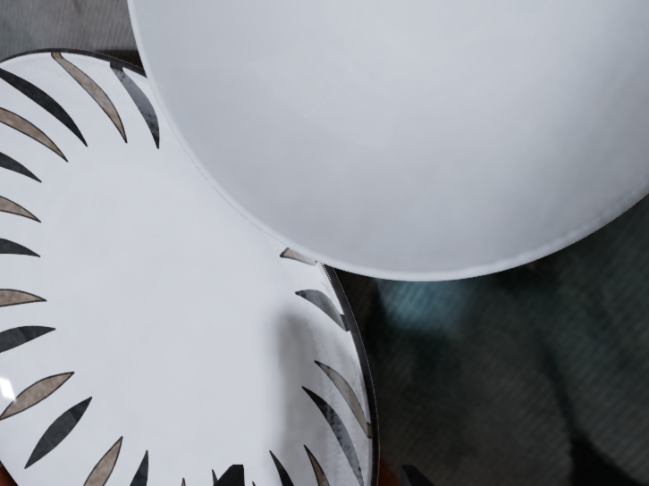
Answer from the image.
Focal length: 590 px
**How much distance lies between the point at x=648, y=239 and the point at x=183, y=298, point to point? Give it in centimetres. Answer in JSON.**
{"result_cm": 13.9}

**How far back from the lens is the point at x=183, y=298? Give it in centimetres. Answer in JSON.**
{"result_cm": 20.1}

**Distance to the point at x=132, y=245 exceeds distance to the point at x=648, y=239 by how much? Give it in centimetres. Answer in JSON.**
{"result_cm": 7.2}

